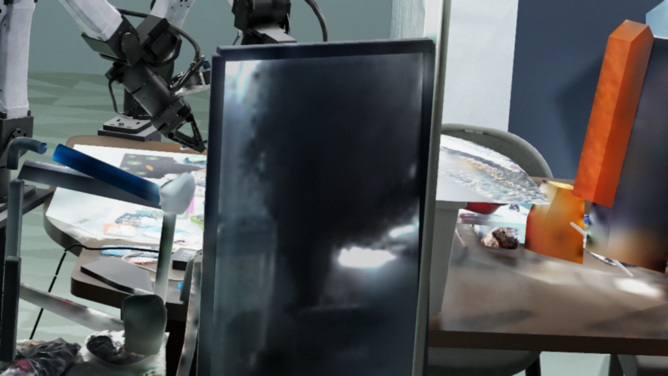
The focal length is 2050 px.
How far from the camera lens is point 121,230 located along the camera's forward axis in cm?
325.3

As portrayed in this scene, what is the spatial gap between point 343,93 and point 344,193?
0.444 feet

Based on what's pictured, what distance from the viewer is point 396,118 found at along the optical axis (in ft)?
8.741

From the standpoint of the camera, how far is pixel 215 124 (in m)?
2.562

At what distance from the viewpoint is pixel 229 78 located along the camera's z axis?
2.553 m

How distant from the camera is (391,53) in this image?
2630 millimetres

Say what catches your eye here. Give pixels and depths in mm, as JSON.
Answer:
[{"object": "dark grey slab", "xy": [113, 269], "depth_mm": 3066}]

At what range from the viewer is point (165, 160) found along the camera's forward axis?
3.686m

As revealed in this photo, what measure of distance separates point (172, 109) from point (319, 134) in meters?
0.884

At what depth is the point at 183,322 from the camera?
3109 millimetres

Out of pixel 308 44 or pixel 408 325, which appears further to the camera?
pixel 408 325

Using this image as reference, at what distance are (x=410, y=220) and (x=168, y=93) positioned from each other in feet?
2.944

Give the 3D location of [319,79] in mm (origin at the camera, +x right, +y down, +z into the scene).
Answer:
(-19, -137, 2604)

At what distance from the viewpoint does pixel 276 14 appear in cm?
347.3

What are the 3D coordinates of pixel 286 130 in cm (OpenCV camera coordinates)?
(-6.1, -7.3, 260.6)

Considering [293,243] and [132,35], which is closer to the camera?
[293,243]

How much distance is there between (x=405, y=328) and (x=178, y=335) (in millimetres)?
494

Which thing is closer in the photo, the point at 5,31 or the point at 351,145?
the point at 351,145
